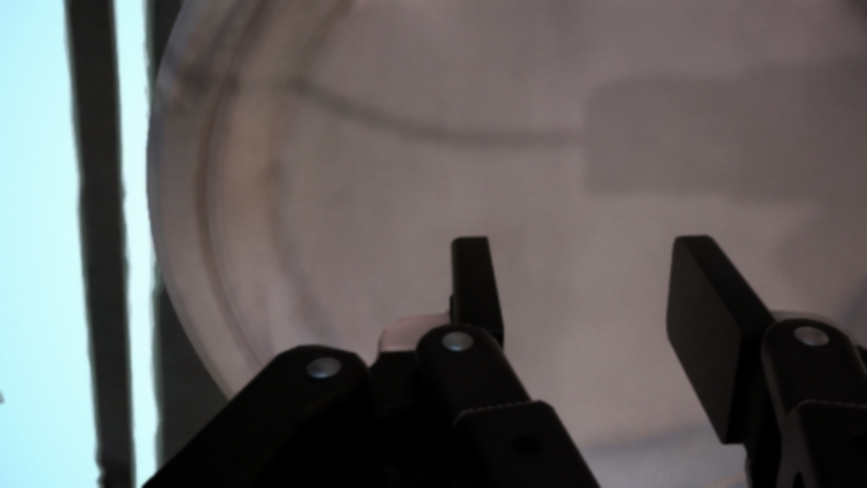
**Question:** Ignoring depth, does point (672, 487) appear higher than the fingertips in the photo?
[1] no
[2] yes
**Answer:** 1

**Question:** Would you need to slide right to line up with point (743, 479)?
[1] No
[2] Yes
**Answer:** 2

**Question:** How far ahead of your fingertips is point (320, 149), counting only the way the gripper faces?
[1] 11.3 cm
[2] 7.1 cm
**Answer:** 2

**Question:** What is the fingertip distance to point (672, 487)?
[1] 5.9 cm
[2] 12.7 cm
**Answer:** 2

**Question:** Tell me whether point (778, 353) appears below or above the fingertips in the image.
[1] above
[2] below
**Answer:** 2

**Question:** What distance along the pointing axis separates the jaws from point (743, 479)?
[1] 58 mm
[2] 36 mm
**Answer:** 1

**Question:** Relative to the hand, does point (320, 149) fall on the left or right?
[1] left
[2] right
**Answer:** 1

